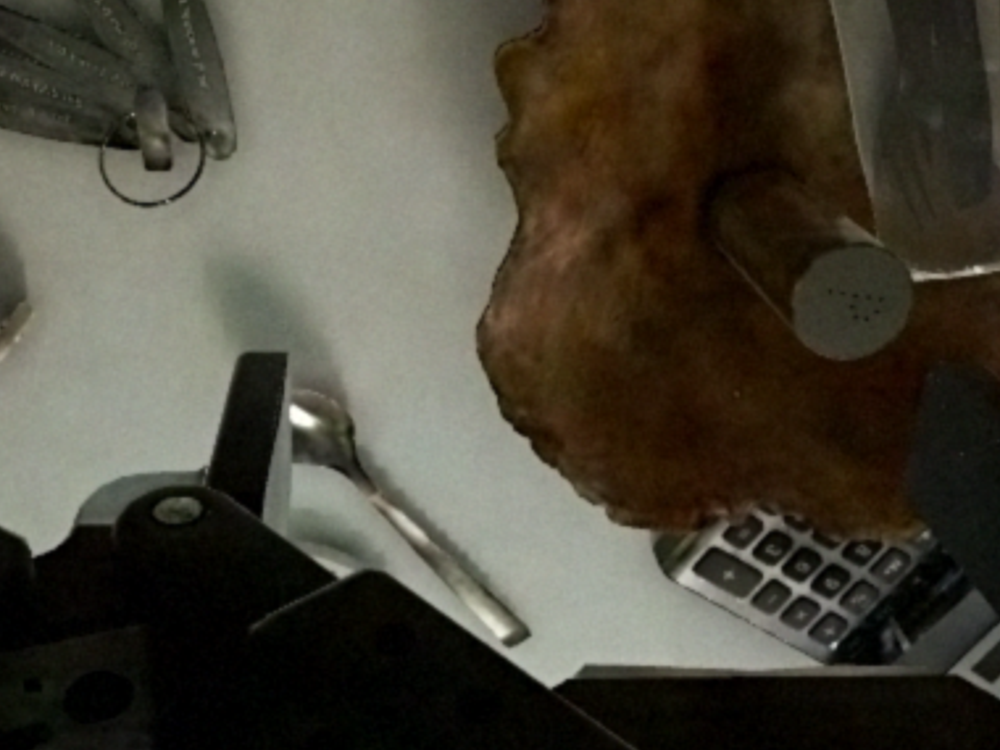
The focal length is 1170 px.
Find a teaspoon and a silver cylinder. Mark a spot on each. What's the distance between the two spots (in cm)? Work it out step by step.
Teaspoon: pixel (317, 422), depth ~ 41.8 cm
Silver cylinder: pixel (751, 214), depth ~ 34.7 cm
Gap in the image plane ~ 15.4 cm
Depth gap = 41.8 - 34.7 = 7.1 cm
Straight-line distance = sqrt(gap in the image plane**2 + depth gap**2) = sqrt(15.4**2 + 7.1**2) = 17.0 cm
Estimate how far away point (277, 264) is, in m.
0.395
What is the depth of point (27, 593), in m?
0.100
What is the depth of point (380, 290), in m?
0.401
